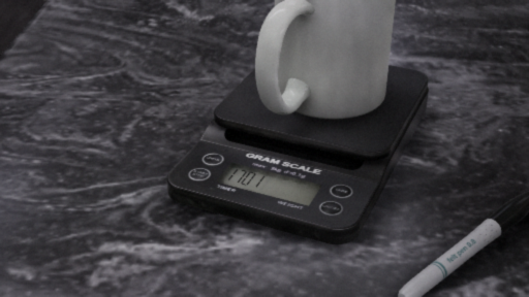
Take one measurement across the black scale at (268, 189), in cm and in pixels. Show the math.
Actual span: about 13.0 cm
Edges: (213, 113), (397, 163)
Span in the image = sqrt((397 - 213)^2 + (163 - 113)^2) = 191 px
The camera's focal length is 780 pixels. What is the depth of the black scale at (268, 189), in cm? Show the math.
Depth = focal length * actual span / span in the image = 780 * 13.0 / 191 = 53.1 cm
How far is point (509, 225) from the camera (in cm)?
47.0
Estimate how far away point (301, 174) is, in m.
0.505
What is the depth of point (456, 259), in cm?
44.1
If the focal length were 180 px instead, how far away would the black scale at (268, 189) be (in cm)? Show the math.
Depth = focal length * actual span / span in the image = 180 * 13.0 / 191 = 12.3 cm
